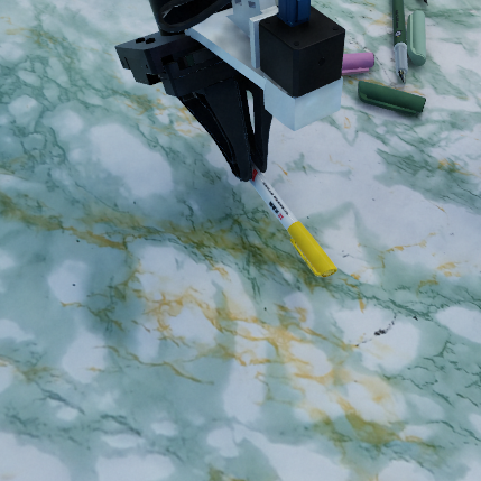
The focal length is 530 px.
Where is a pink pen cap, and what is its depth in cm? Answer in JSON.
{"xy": [351, 62], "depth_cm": 45.1}
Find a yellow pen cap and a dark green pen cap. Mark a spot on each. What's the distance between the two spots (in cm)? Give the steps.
Yellow pen cap: at (325, 268), depth ~ 33.5 cm
Dark green pen cap: at (404, 105), depth ~ 43.8 cm
Gap across the image ~ 15.0 cm
Depth gap = 43.8 - 33.5 = 10.3 cm
Straight-line distance = sqrt(gap across the image**2 + depth gap**2) = sqrt(15.0**2 + 10.3**2) = 18.2 cm
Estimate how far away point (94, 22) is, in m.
0.466
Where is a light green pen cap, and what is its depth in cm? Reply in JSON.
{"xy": [417, 39], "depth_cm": 46.5}
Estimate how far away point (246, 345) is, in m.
0.348
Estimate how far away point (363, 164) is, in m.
0.418
